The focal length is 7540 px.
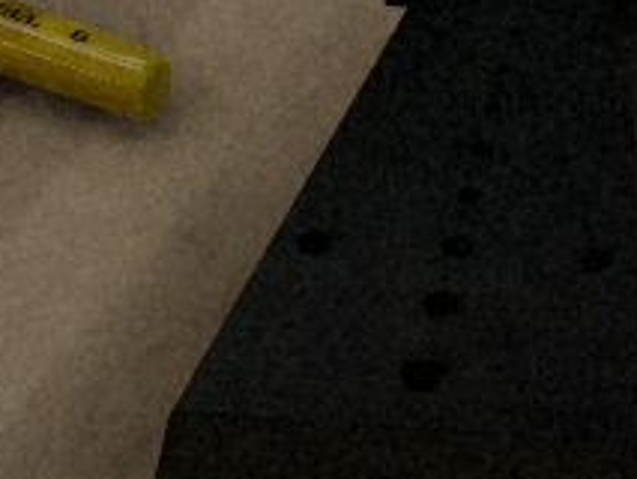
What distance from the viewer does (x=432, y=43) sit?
2066 mm

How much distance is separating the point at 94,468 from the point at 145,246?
0.306ft

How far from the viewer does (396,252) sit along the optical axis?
2009mm

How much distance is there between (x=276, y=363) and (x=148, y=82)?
0.578 ft

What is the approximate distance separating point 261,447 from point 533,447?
7.5cm

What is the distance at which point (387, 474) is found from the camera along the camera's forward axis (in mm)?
1981

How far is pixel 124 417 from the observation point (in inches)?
80.74

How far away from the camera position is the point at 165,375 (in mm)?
2062

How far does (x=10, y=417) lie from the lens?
6.745 feet

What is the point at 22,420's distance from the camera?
6.740ft

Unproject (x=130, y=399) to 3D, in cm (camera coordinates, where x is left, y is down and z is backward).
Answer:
(5.1, 4.4, -205.6)

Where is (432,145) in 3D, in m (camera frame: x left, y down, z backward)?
(-0.031, -0.025, -2.037)

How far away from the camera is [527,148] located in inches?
80.00
